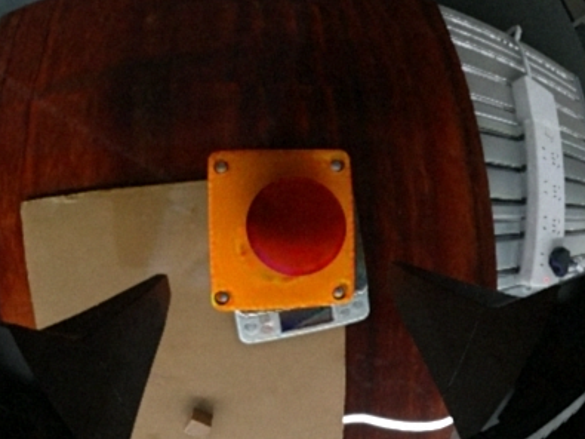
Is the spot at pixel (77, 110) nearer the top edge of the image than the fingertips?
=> Yes.
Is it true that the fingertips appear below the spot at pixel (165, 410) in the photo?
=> No.
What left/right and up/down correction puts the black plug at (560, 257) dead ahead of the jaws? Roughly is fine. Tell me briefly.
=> The move is 0.34 m right and 0.05 m down.
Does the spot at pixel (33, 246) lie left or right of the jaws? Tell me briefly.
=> For the spot at pixel (33, 246), it's left.
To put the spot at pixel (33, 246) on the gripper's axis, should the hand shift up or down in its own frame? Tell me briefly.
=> The gripper should go down.
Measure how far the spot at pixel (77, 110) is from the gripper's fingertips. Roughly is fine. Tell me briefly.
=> Something like 0.25 m.
